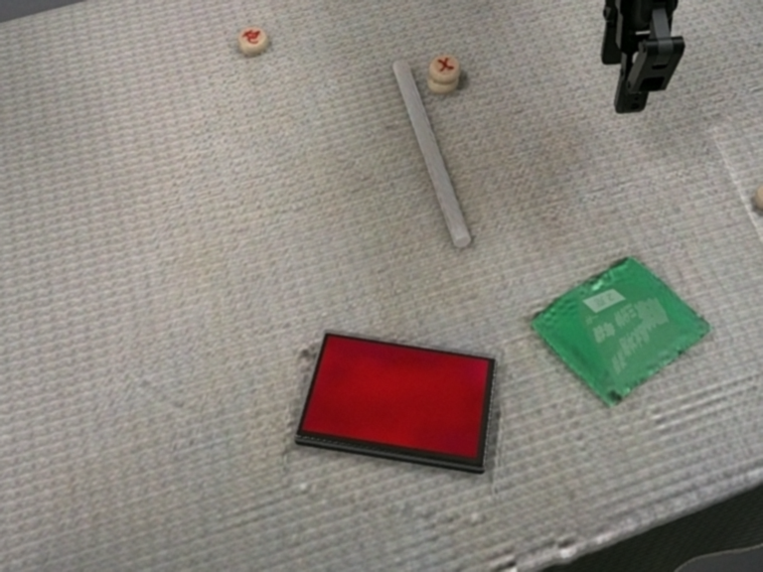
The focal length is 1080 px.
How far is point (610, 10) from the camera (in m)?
0.77
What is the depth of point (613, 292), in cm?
76.6
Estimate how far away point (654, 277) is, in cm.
77.5
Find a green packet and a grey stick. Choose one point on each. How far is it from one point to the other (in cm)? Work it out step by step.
Green packet: pixel (617, 348), depth ≈ 74.0 cm
Grey stick: pixel (410, 92), depth ≈ 86.4 cm
Gap in the image plane ≈ 24.1 cm
Depth gap = 86.4 − 74.0 = 12.4 cm
Straight-line distance = √(gap in the image plane² + depth gap²) = √(24.1² + 12.4²) = 27.1 cm
